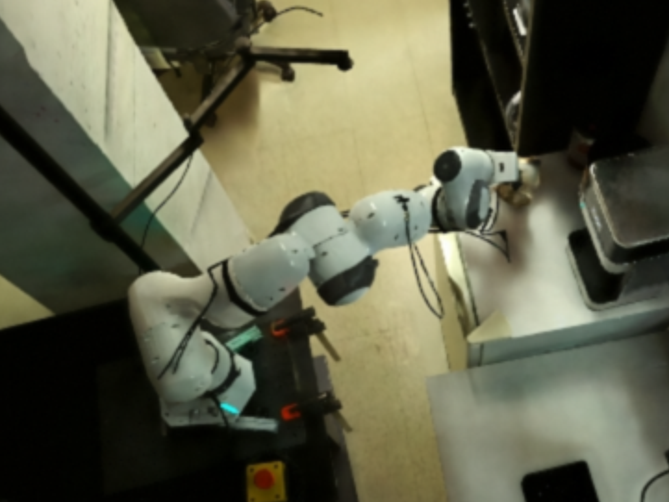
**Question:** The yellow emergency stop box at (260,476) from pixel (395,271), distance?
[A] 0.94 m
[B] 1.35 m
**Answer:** B

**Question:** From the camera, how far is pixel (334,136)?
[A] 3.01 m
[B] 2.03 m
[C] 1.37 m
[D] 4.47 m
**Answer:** A

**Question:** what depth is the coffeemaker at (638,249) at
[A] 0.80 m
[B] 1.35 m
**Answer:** B

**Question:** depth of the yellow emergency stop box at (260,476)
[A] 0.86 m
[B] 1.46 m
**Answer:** B

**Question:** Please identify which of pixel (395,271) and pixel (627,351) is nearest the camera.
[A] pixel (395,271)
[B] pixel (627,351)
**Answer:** B

